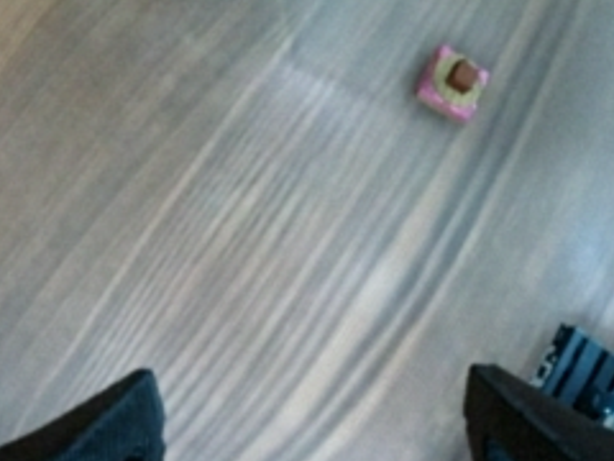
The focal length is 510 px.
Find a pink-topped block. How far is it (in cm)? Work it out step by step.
Pixel: (448, 83)
Edge pixels: (424, 71), (478, 97)
Apparent span = √((478 − 424)² + (97 − 71)²) = 60 px
Real span ≈ 3.2 cm
Distance from the camera = focal length × real span ÷ apparent span = 510 × 3.2 ÷ 60 = 27.2 cm
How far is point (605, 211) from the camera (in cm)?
28.8
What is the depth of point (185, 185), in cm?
24.7
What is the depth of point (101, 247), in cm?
23.6
